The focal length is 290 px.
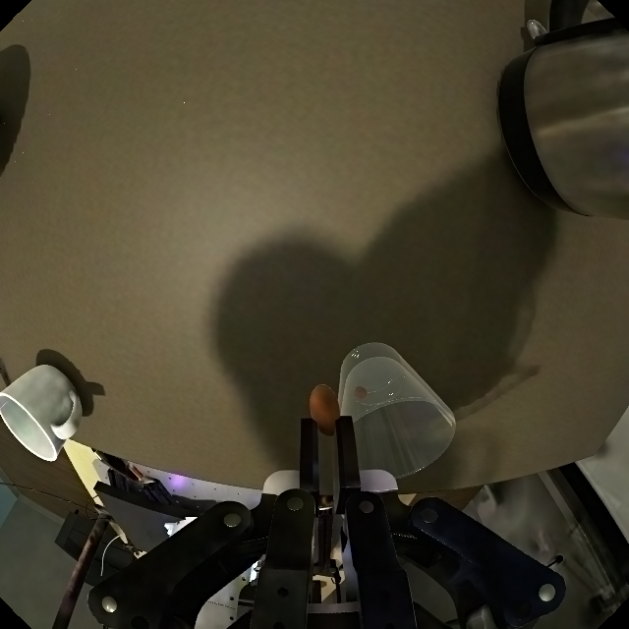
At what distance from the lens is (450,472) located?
0.305m

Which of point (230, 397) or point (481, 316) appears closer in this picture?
point (481, 316)

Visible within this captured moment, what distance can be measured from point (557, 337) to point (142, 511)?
650mm

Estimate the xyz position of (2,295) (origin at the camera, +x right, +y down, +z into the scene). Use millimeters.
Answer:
(-350, -21, 190)

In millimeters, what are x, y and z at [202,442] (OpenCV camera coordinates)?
(-115, 132, 265)

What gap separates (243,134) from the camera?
15.9 cm

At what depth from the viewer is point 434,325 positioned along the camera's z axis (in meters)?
0.218

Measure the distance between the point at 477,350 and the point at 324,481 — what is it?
0.216 meters

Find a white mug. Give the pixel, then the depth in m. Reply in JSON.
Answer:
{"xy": [41, 425], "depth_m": 0.168}

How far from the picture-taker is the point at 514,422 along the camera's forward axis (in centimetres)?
27.5

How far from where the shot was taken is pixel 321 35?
5.12 inches

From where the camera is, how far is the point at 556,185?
0.133m

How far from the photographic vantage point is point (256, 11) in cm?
11.8

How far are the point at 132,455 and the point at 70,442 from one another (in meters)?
0.271

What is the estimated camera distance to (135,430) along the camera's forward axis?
0.261m

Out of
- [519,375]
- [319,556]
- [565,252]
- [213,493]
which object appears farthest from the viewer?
[319,556]

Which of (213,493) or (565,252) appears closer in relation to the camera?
(565,252)

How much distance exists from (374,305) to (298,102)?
151 mm

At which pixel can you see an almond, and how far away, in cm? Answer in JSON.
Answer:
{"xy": [326, 405], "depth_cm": 10.7}
